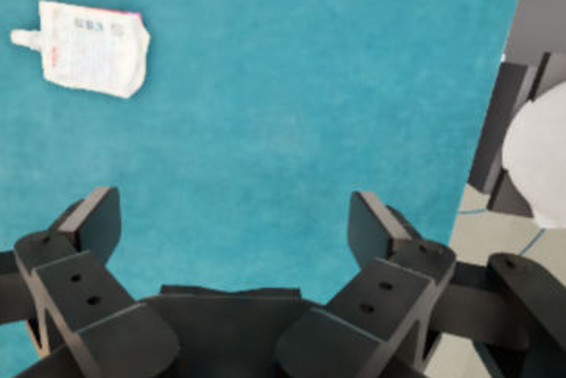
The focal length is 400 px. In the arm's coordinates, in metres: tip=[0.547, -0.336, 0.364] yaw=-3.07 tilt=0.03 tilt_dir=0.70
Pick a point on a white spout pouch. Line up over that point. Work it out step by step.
White spout pouch: at (98, 45)
Where the gripper would land: (245, 90)
Error right in the image ~ -0.142 m
Error up in the image ~ 0.045 m
Image right, in the arm's axes = (cos(yaw), sin(yaw)) = (cos(-3.07), sin(-3.07)) = (-0.997, -0.072)
Image up, in the arm's axes = (-sin(yaw), cos(yaw)) = (0.072, -0.997)
Move = error right * image right + error up * image up = -0.142 * (-0.997, -0.072) + 0.045 * (0.072, -0.997) = (0.145, -0.035) m
Goal = tip + move = (0.547, -0.336) + (0.145, -0.035) = (0.692, -0.371) m
Distance to move = sqrt(0.145**2 + (-0.035)**2) = 0.149 m
Lined up before the move (within 0.02 m)? 0.149 >= 0.02, so no
